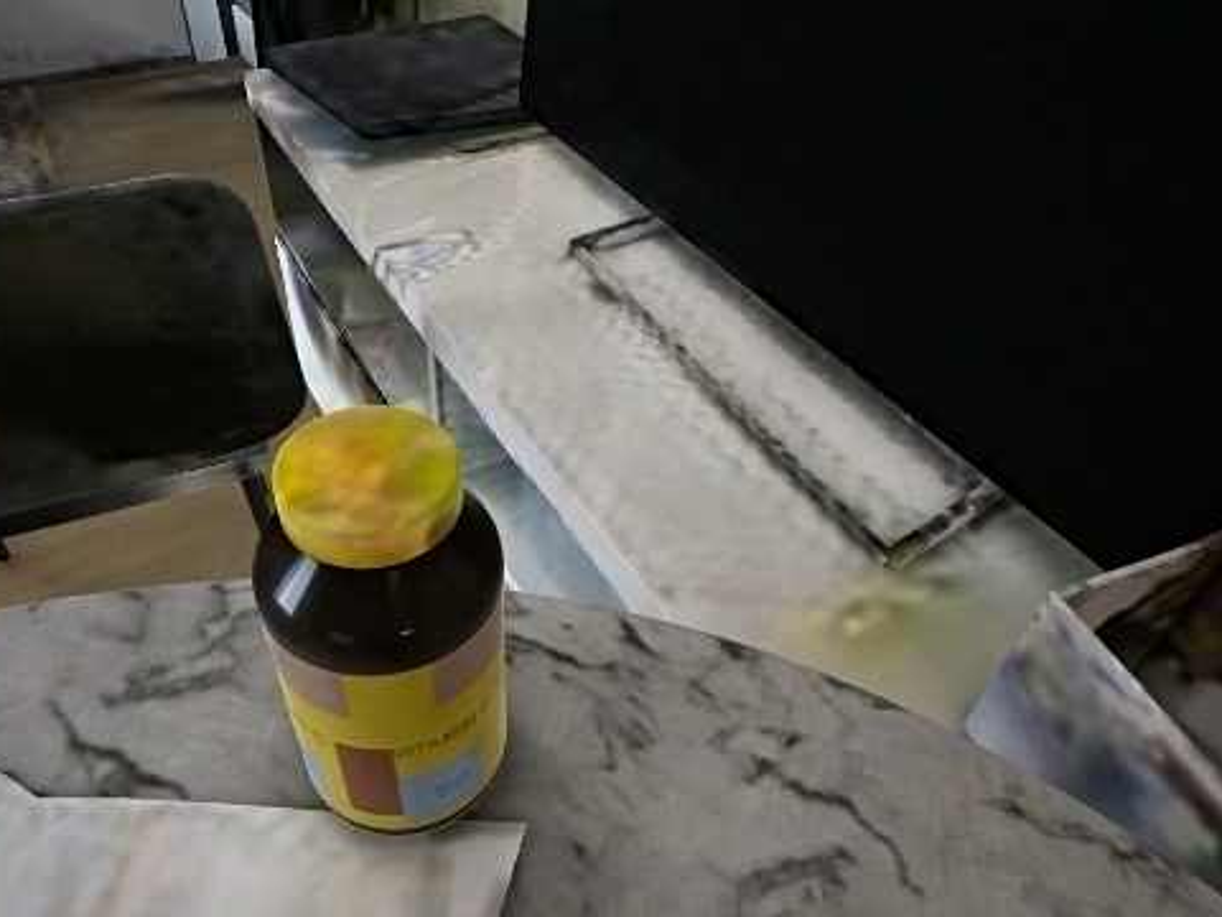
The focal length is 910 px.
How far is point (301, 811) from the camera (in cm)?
35.6
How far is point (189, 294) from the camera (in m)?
0.701
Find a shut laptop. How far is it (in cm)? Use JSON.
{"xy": [454, 57], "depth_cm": 123.5}
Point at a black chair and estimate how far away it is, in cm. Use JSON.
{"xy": [103, 411], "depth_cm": 73.8}
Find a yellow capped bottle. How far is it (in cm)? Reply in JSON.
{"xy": [352, 701], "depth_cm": 28.6}
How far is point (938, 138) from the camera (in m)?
0.630
